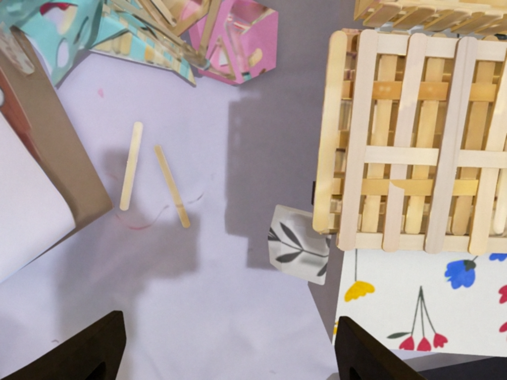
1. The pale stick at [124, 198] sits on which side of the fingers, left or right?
left
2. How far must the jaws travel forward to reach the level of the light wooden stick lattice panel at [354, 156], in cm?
7.5 centimetres
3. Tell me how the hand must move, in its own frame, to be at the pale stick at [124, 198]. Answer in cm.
left by 14.1 centimetres, down by 5.8 centimetres and forward by 25.5 centimetres
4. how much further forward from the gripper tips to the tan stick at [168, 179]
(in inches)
10.3 inches
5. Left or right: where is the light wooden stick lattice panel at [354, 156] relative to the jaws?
right
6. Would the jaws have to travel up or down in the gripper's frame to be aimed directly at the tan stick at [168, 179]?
down
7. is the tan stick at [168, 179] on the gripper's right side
no
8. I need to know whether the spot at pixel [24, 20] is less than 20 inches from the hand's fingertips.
yes
